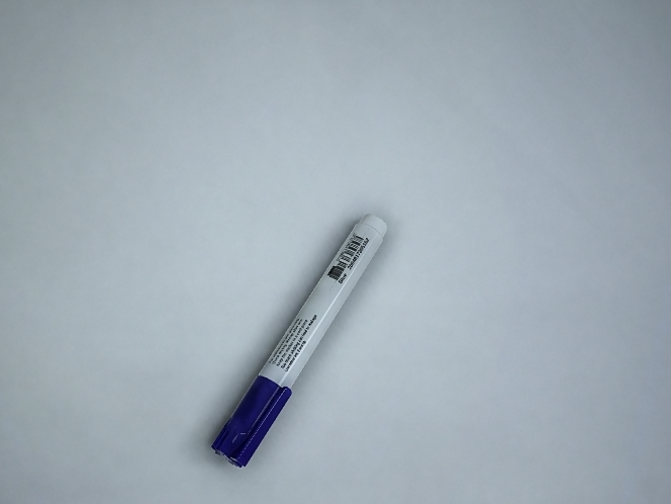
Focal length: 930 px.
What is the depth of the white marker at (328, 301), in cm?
40.7
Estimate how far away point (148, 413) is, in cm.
39.9
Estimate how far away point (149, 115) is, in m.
0.427
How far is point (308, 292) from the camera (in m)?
0.429
